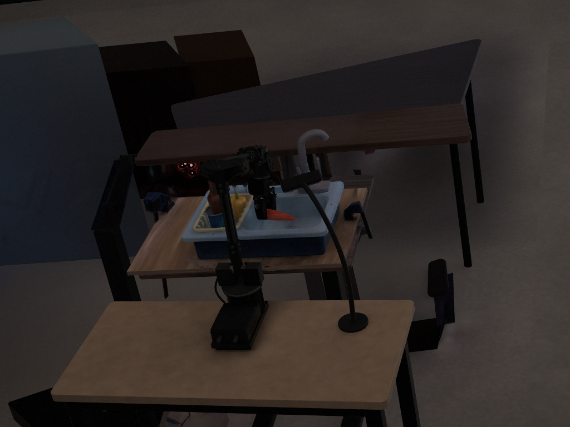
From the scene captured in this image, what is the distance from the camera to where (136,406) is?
8.545ft

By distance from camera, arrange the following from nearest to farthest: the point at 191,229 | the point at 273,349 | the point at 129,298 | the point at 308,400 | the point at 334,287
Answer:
the point at 308,400 < the point at 273,349 < the point at 191,229 < the point at 334,287 < the point at 129,298

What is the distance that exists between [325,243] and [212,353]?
17.28 inches

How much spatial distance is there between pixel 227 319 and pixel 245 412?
233mm

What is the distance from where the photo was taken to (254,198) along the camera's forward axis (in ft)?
9.427

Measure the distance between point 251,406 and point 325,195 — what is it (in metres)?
0.694

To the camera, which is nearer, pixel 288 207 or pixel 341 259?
pixel 341 259

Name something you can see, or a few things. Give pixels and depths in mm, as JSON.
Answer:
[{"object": "blue clamp", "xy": [156, 203], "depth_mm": 3185}, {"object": "gray faucet spout", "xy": [300, 148], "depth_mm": 2972}, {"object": "yellow dish rack", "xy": [195, 229], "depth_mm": 2929}]

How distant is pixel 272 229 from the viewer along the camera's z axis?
2.872m

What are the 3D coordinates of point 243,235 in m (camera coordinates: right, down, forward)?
(-0.105, 0.056, 2.875)

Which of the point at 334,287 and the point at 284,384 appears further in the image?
the point at 334,287

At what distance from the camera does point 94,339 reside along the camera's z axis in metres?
2.788

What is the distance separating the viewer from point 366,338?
2586 millimetres

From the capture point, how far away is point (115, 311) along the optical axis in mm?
2888

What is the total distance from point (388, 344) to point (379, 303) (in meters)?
0.169

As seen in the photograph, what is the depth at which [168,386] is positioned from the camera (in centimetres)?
256.5

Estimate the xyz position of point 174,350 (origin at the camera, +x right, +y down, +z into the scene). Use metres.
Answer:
(-0.262, 0.325, 2.685)

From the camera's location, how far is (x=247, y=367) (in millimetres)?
2571
